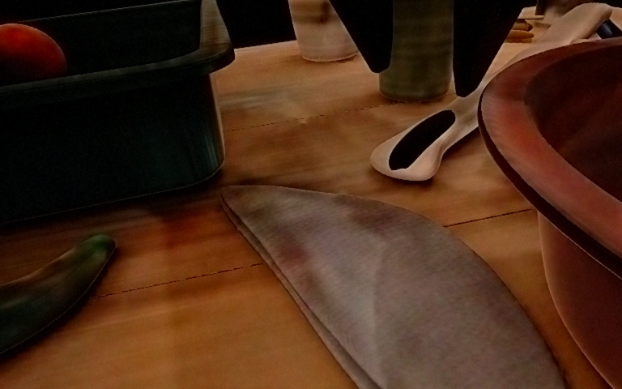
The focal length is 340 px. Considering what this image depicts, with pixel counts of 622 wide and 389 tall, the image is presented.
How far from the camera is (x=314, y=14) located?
36.5 cm

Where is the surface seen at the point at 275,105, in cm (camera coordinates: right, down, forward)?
(-3.1, -7.8, 30.1)

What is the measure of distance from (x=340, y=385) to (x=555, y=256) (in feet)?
0.230

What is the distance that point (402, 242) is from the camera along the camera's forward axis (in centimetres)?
13.6

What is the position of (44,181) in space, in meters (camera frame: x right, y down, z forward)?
(-0.135, -0.006, 0.174)

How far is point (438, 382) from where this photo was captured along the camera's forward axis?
9.6 centimetres

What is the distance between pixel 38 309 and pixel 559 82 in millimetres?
192

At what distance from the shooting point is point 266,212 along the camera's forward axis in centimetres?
16.4

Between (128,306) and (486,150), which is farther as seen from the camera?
(486,150)

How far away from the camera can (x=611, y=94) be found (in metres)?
0.117

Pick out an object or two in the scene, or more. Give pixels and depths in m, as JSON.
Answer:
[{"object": "grey cloth", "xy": [417, 297], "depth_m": 0.117}, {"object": "green toy chilli", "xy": [74, 274], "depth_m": 0.134}]

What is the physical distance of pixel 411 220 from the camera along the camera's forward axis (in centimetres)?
14.9

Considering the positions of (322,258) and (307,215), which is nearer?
(322,258)

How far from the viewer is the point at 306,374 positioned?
4.26 inches

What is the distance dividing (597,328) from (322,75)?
326 mm

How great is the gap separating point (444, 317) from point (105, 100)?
16.8 centimetres

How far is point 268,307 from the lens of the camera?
13.0 centimetres

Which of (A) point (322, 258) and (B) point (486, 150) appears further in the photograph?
(B) point (486, 150)
